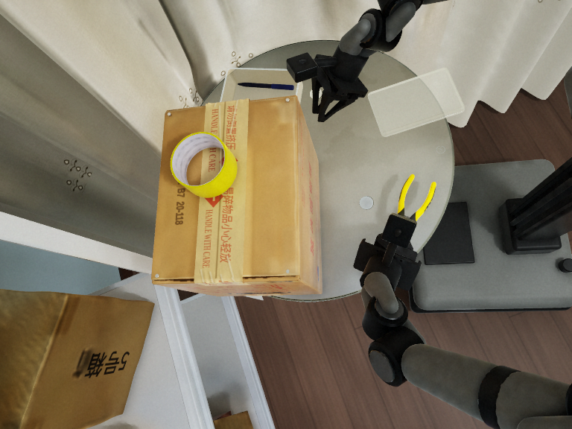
**Question:** Is the distance from the camera to the translucent plastic box lid at pixel [440, 91] smaller than the distance from the camera to the brown cardboard box at pixel [232, 234]?
**Answer:** nope

**Question:** What's the depth of the yellow tape roll at pixel [199, 141] in this frame?
**Answer:** approx. 0.605 metres

**Question:** Next, the distance between the spot at [81, 315] and the brown cardboard box at pixel [232, 234].
**Answer:** approx. 0.255 metres

**Question:** Length of the straight line joining the translucent plastic box lid at pixel [440, 91] and the yellow tape roll at pixel [199, 141]?
**Answer:** approx. 0.533 metres

